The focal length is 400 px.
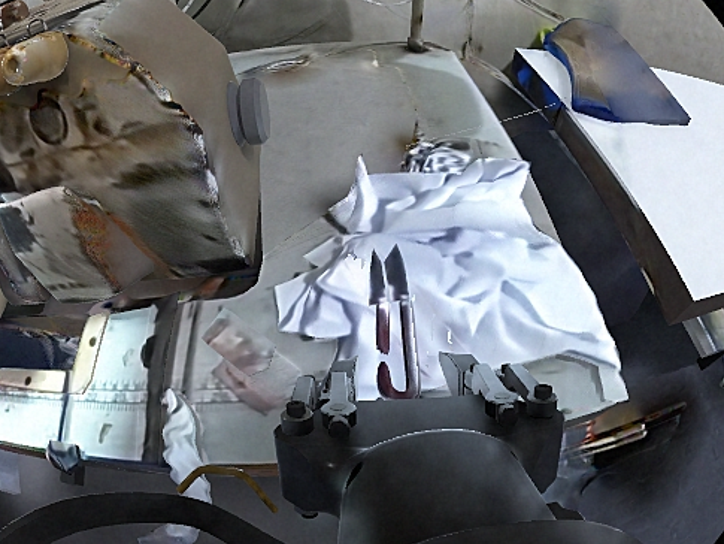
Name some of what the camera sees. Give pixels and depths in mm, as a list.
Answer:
- thread snips [412,378]: 223 mm
- sewing machine [181,184]: 213 mm
- pinkish rectangular sheet [245,340]: 248 mm

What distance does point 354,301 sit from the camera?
0.824 feet

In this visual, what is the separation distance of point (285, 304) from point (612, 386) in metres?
0.219

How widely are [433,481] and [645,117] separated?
502mm

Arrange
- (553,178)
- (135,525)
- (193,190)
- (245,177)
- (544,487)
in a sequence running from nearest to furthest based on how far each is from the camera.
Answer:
(544,487), (193,190), (245,177), (553,178), (135,525)

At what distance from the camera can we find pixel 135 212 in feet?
0.730

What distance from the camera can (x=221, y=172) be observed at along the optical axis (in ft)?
0.753

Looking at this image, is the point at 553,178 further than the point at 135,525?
No

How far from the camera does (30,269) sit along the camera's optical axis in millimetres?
222

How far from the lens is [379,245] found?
268 millimetres

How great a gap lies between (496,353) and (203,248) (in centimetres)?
20.1

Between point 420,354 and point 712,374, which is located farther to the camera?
point 712,374

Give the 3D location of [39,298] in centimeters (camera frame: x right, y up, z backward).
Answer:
(-24.4, -2.4, -23.6)

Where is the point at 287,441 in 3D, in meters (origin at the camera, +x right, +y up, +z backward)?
(-0.022, -0.050, -0.110)

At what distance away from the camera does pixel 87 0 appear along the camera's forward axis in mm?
161

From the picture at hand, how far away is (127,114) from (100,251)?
94 millimetres

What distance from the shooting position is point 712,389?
2.727ft

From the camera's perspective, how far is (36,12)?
0.555 feet
